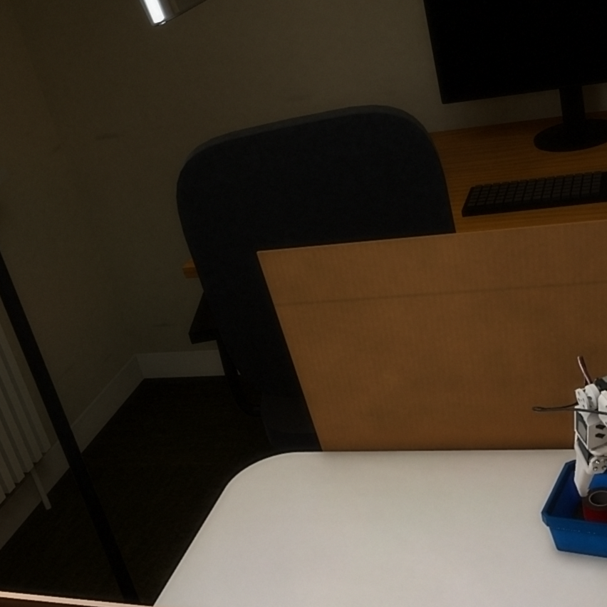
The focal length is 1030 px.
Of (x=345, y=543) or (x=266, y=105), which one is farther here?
(x=266, y=105)

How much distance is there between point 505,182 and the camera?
2230 mm

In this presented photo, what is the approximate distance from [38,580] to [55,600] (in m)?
2.15

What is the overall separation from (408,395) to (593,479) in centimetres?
27.2

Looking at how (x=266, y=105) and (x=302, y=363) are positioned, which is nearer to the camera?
(x=302, y=363)

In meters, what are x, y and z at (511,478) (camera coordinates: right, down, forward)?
(0.267, 0.225, 1.315)

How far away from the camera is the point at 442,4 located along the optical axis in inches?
93.15

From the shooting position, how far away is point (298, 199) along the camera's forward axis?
174.0 cm

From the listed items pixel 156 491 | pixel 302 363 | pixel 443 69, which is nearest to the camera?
pixel 302 363

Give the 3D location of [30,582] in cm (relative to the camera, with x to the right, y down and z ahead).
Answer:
(-69.1, 70.6, 261.8)

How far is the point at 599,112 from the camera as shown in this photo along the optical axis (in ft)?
8.43

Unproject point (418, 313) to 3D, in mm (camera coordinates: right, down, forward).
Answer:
(145, 12, 1294)

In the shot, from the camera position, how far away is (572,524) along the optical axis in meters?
1.13

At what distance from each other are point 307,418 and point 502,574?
3.091 ft

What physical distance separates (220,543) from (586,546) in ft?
1.54

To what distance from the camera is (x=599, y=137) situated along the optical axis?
7.806ft

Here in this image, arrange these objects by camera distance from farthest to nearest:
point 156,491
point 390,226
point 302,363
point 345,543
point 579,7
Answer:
1. point 156,491
2. point 579,7
3. point 390,226
4. point 302,363
5. point 345,543

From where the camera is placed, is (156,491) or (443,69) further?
(156,491)

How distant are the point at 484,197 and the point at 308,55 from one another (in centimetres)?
82.4

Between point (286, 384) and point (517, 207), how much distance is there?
610 mm

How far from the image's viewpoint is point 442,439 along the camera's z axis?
1400mm

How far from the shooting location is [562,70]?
2.35m

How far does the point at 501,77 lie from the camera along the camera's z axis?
2.40m
